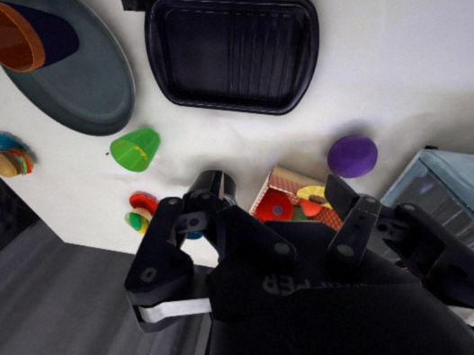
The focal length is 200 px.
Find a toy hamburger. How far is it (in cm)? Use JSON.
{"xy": [4, 160], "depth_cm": 48.7}
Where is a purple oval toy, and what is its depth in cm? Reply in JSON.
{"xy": [349, 164], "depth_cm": 33.4}
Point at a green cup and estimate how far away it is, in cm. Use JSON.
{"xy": [149, 147], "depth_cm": 38.8}
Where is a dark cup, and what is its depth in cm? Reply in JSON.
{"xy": [57, 44], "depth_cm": 28.9}
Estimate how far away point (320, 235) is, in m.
0.095
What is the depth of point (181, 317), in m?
0.081
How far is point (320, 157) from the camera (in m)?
0.407
